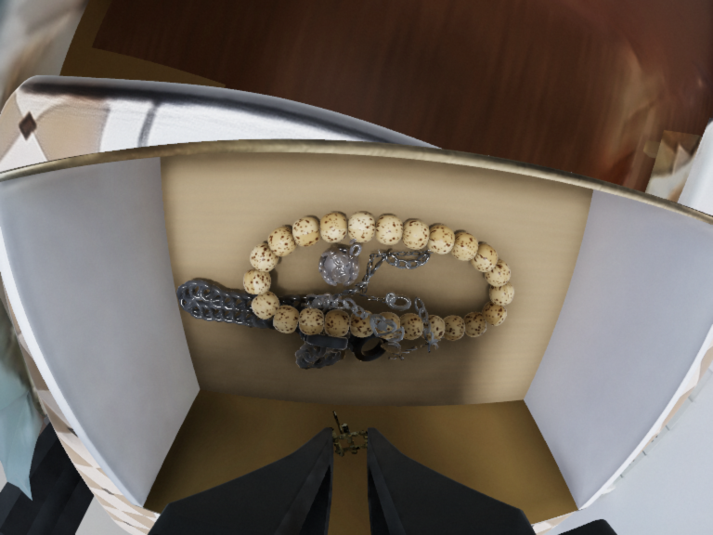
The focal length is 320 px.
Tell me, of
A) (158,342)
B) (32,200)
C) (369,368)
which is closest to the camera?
(32,200)

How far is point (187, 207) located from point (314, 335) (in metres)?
0.066

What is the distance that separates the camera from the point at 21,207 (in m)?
0.043

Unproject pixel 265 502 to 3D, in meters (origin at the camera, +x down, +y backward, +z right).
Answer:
(0.039, -0.043, -0.015)

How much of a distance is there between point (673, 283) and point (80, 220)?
0.558ft

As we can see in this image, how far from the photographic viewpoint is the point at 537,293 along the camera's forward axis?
0.398ft

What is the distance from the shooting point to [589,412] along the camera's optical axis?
0.095 meters

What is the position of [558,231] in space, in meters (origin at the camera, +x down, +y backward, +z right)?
(-0.014, -0.111, 0.080)

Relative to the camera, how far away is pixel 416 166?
10.2cm

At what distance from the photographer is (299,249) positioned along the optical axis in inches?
4.47

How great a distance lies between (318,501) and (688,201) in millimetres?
672

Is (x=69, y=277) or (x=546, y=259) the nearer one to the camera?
(x=69, y=277)

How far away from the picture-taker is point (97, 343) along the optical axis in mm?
71

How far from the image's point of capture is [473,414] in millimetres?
139

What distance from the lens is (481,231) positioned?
11.1 centimetres

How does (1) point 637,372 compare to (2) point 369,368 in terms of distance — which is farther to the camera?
(2) point 369,368

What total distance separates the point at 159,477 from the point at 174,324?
6.5cm

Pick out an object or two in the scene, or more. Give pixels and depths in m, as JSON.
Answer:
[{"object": "black ring", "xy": [339, 343], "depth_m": 0.110}, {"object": "chunky chain bracelet", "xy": [222, 306], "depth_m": 0.117}, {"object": "thin silver chain bracelet", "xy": [393, 344], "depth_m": 0.115}, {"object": "speckled bead bracelet", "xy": [495, 275], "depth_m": 0.107}]
